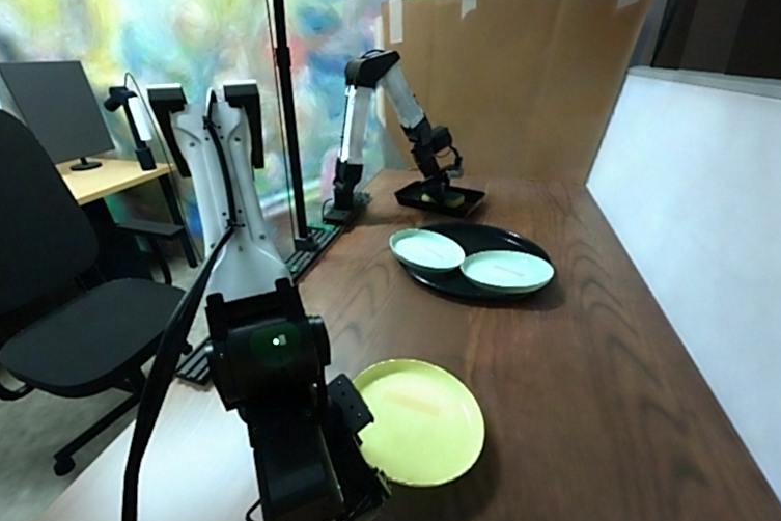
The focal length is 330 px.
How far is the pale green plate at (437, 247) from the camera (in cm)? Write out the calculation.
Real size: about 18.7 cm
Opposite edges: (390, 238), (461, 262)
Size in the image = sqrt((461 - 390)^2 + (262 - 238)^2) = 75 px
Depth = focal length * real size / size in the image = 330 * 18.7 / 75 = 82.3 cm
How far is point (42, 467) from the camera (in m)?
1.193
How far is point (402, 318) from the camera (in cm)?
67.1
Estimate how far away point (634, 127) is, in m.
0.943
